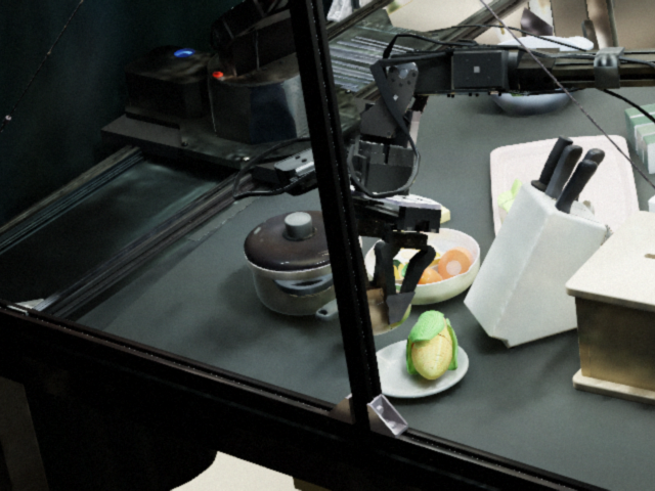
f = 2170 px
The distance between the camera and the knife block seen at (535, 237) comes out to 6.6 ft.
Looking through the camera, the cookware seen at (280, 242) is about 7.1 ft away.
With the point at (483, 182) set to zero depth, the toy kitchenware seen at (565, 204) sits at -1.2 ft.
